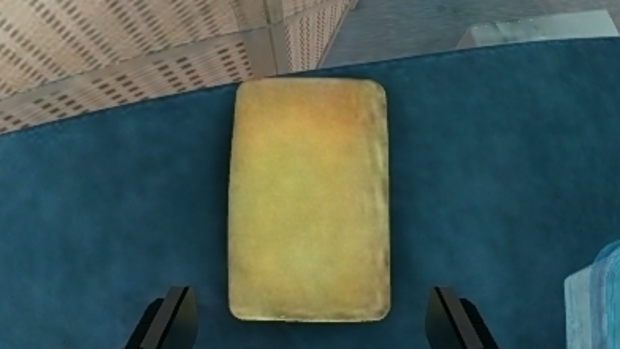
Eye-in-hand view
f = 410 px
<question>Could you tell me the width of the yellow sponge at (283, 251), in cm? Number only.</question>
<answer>6.8</answer>
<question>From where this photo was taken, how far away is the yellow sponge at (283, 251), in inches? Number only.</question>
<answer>6.6</answer>
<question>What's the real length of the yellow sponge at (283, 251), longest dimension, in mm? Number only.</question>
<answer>108</answer>
